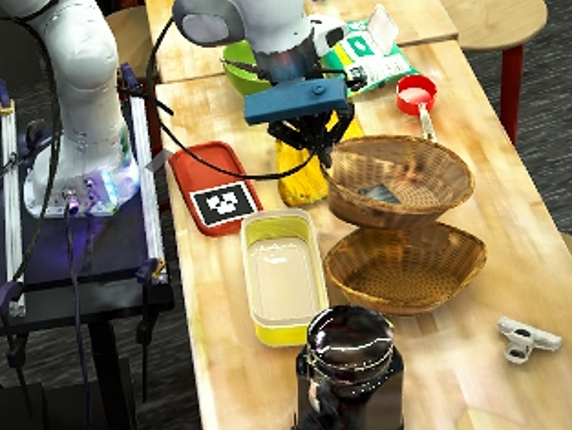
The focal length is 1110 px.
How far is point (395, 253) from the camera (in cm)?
172.1
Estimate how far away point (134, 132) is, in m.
2.226
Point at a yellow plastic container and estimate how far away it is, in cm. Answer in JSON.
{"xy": [286, 264], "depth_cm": 175.9}
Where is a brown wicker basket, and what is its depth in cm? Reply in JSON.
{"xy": [439, 183], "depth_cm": 167.2}
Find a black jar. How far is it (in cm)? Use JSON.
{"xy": [337, 376], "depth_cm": 137.9}
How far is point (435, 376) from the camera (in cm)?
155.6
